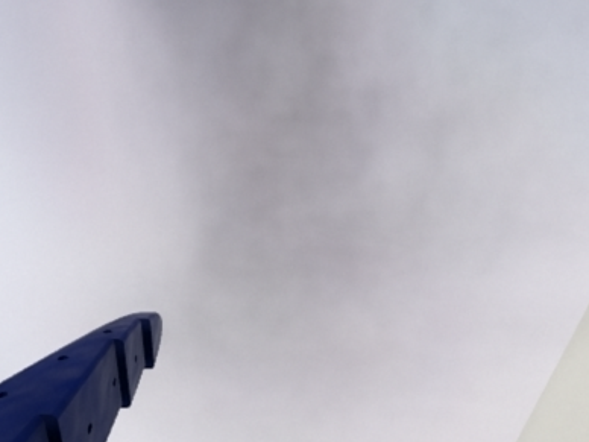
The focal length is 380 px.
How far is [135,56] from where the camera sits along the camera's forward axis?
0.077m

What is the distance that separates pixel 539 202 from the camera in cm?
10.4

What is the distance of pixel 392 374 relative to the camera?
129 millimetres

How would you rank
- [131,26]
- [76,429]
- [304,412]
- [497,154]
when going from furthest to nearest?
[304,412]
[497,154]
[131,26]
[76,429]

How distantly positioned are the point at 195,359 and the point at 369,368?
5.8 cm

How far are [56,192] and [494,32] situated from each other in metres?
0.101

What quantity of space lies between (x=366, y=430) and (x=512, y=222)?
9.2 cm

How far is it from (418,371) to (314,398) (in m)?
0.036

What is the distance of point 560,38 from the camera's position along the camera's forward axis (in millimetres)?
87

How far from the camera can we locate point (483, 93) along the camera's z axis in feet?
0.295

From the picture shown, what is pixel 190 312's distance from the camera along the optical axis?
0.354 ft

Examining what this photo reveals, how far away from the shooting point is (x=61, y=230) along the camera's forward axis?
9.2 cm

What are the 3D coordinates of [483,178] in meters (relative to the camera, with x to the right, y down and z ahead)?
(0.044, -0.009, 0.099)

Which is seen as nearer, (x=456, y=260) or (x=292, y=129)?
(x=292, y=129)

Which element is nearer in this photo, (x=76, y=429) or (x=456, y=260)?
(x=76, y=429)

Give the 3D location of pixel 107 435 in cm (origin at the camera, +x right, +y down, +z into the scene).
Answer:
(-3.0, 3.5, 5.4)

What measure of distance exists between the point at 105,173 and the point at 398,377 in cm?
11.2

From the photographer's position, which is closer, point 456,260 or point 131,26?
point 131,26

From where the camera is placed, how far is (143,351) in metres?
0.071

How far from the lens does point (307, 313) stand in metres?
0.113

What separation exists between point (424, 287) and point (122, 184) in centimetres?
8.7

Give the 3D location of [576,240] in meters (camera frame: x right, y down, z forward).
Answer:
(0.073, 0.006, 0.111)

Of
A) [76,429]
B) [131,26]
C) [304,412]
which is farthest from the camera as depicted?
[304,412]
